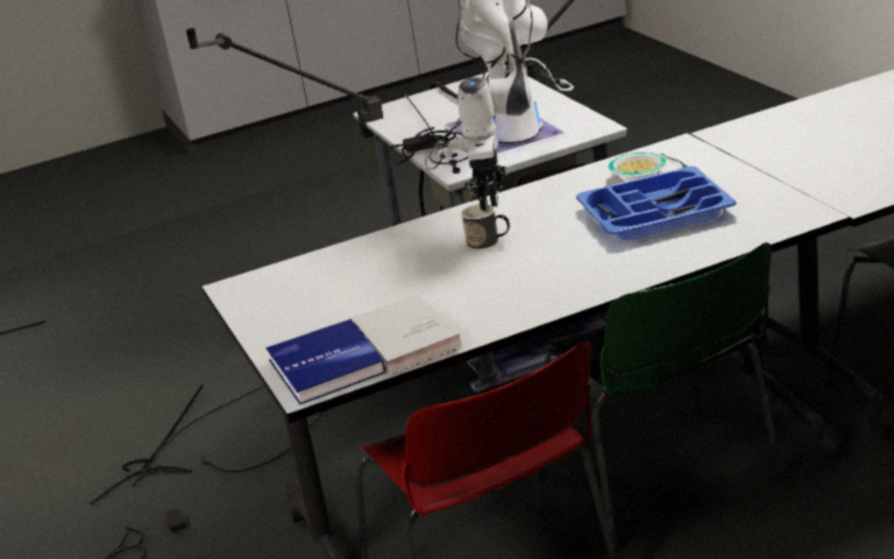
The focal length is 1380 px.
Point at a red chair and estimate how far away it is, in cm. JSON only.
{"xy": [433, 452], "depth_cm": 300.9}
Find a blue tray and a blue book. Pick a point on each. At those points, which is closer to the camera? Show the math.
Blue tray: pixel (636, 221), depth ~ 354.9 cm
Blue book: pixel (335, 353), depth ~ 315.5 cm
Compare the depths: 315.5 < 354.9
Answer: blue book
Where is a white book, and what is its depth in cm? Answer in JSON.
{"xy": [413, 345], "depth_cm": 312.8}
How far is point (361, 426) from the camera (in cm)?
429.6
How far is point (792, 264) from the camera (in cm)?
481.0
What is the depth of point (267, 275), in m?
3.649
